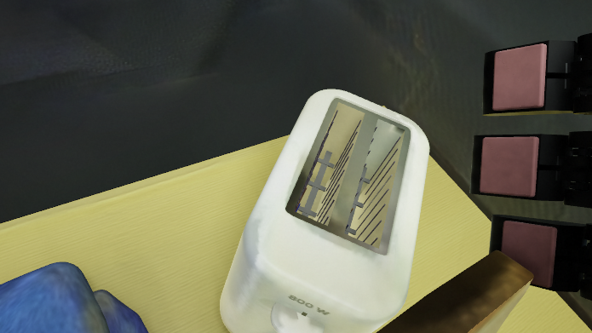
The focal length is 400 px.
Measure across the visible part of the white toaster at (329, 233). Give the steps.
True span ≈ 12.7 cm
Edges: (255, 204), (412, 266)
Apparent span = sqrt((412 - 255)^2 + (266 - 204)^2) = 169 px
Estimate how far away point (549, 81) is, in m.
0.150
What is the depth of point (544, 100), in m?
0.150
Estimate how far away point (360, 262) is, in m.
0.293
